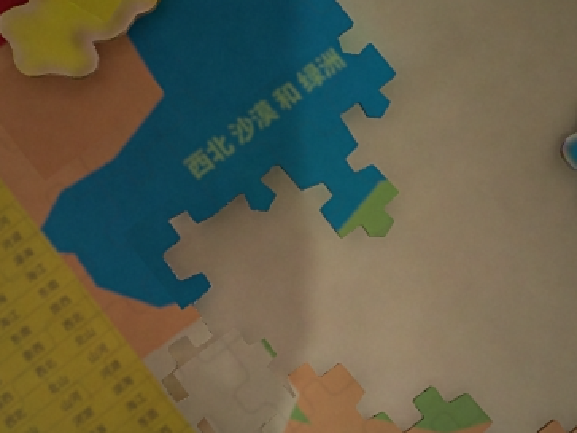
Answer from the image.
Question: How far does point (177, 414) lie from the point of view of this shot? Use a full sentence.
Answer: Relative to the camera, point (177, 414) sits at a depth of 12.3 centimeters.

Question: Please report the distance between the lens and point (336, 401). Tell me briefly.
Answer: The camera depth at point (336, 401) is 12.6 centimeters.

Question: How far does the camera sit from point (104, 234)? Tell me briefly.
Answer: Measured from the camera, point (104, 234) is 13.2 centimeters away.

